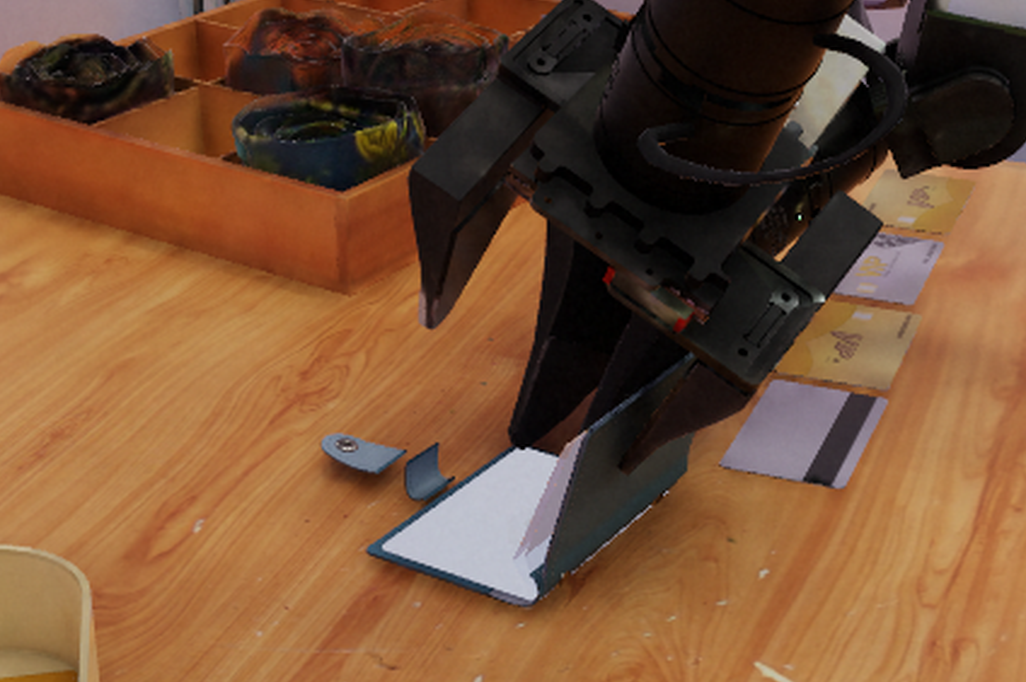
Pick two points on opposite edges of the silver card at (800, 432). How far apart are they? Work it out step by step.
True span: about 5.3 cm
Endpoints: (745, 422), (866, 444)
Apparent span = sqrt((866 - 745)^2 + (444 - 422)^2) = 123 px
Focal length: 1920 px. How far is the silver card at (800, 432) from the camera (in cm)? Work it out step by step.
Depth = focal length * true span / apparent span = 1920 * 5.3 / 123 = 82.7 cm
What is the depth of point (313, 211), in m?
0.917
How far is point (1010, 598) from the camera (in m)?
0.720
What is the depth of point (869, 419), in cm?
83.8
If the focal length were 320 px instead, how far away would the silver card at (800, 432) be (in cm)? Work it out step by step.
Depth = focal length * true span / apparent span = 320 * 5.3 / 123 = 13.8 cm
